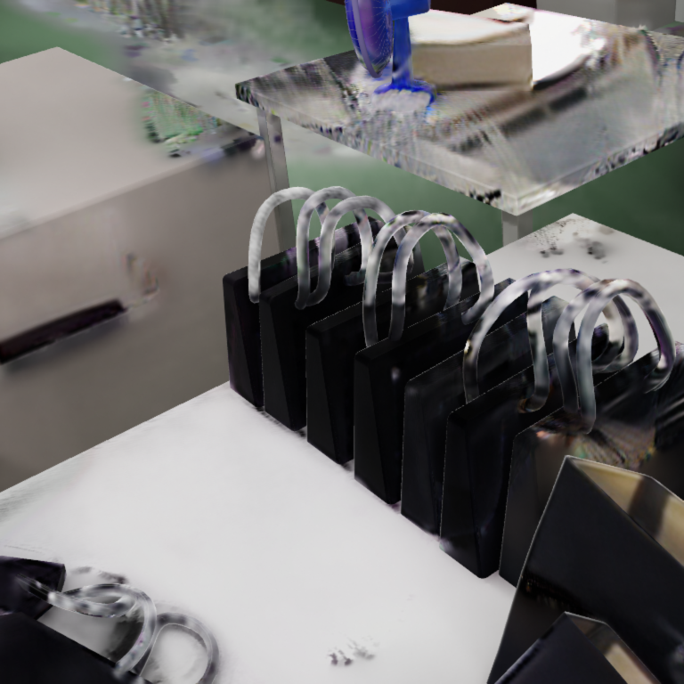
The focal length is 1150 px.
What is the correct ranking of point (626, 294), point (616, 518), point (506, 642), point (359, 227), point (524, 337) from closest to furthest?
point (616, 518), point (506, 642), point (626, 294), point (524, 337), point (359, 227)

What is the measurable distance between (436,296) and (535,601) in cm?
44.9

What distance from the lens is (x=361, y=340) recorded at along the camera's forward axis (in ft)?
4.243

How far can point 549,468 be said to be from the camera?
3.459 ft

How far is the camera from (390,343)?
1.213 m

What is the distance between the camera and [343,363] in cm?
129.0

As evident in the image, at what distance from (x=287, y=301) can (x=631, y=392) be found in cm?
43.6

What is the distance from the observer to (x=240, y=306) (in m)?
1.386

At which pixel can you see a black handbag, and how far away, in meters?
(433,345), 1.230 meters

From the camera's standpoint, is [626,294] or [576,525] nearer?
[576,525]

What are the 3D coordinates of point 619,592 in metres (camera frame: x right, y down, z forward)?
(0.217, 0.196, 0.904)

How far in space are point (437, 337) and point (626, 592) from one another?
40.7cm

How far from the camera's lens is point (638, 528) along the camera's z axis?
0.881 meters

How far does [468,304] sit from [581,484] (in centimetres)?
37.6

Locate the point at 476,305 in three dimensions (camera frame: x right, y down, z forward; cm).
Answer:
(14.2, -3.8, 121.7)

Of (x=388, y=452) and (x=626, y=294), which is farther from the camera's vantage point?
(x=388, y=452)

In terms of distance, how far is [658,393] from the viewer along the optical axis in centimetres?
112.4

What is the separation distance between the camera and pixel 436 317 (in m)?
1.246
